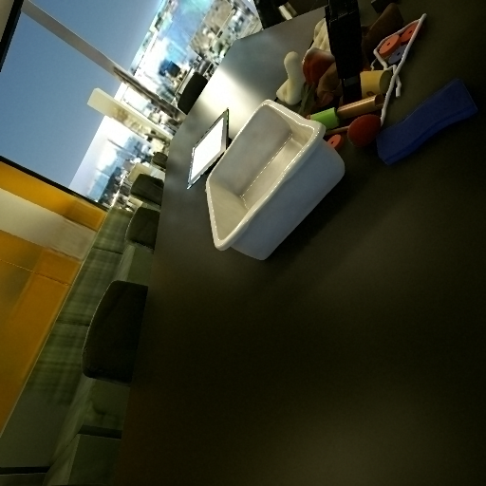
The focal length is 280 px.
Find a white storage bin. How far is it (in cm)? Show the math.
Position in the image: (299, 169)
Edges: (218, 249), (316, 121)
Apparent size = sqrt((316 - 218)^2 + (249 - 121)^2) = 161 px
True size ≈ 25.6 cm
Distance = focal length * true size / apparent size = 280 * 25.6 / 161 = 44.5 cm
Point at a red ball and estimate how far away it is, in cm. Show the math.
Position in the image: (360, 130)
Edges: (354, 119), (373, 138)
Apparent size = sqrt((373 - 354)^2 + (138 - 119)^2) = 27 px
True size ≈ 4.3 cm
Distance = focal length * true size / apparent size = 280 * 4.3 / 27 = 44.6 cm
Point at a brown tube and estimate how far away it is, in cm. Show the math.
Position in the image: (368, 104)
Edges: (336, 115), (384, 99)
Apparent size = sqrt((384 - 336)^2 + (115 - 99)^2) = 51 px
True size ≈ 8.8 cm
Distance = focal length * true size / apparent size = 280 * 8.8 / 51 = 48.3 cm
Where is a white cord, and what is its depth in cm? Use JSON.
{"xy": [422, 19], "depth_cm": 47.3}
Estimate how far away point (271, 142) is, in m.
0.73
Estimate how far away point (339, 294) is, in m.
0.37
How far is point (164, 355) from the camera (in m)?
0.72
